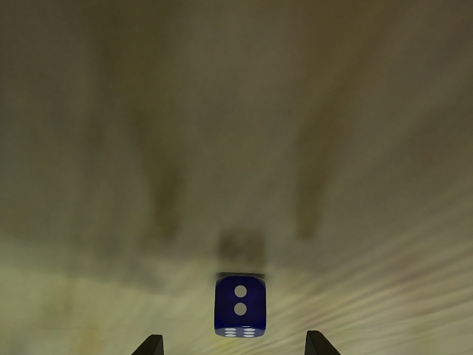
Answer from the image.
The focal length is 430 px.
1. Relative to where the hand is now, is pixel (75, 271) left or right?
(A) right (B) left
B
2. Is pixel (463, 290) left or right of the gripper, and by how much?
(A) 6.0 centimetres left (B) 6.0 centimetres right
B
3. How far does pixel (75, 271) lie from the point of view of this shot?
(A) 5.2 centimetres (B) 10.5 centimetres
B
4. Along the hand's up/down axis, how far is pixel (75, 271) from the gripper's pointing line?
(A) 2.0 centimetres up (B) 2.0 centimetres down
A
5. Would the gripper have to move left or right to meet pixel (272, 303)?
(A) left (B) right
B
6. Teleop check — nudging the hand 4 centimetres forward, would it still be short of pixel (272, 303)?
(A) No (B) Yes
A
